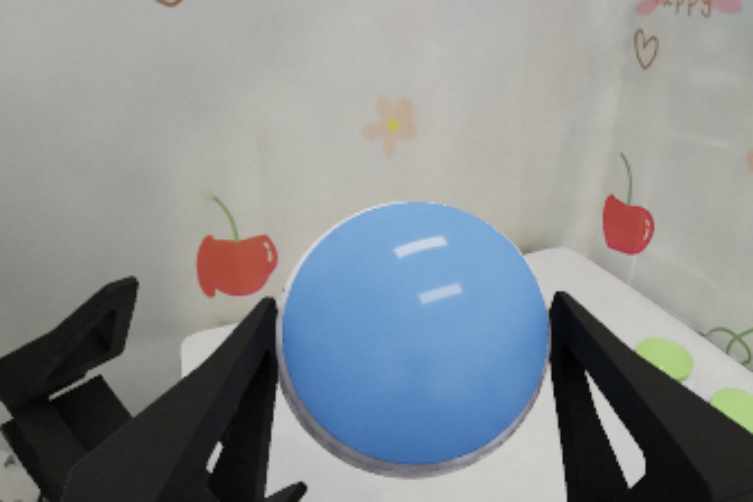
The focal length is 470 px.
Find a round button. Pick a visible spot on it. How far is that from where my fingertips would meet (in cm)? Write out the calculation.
Where the fingertips would meet: pixel (414, 311), depth ≈ 13.0 cm
Round button: pixel (373, 344), depth ≈ 10.8 cm
Forward = object depth - fingertip depth = 10.8 - 13.0 = -2.2 cm
Right of the fingertips ≈ -1.1 cm
Down from the fingertips ≈ 0.4 cm
Straight-line distance = √(forward² + right² + down²) = √((-2.2)² + (-1.1)² + 0.4²) = 2.5 cm
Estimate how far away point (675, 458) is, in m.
0.063
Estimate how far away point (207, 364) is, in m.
0.093
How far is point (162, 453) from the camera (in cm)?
6.6
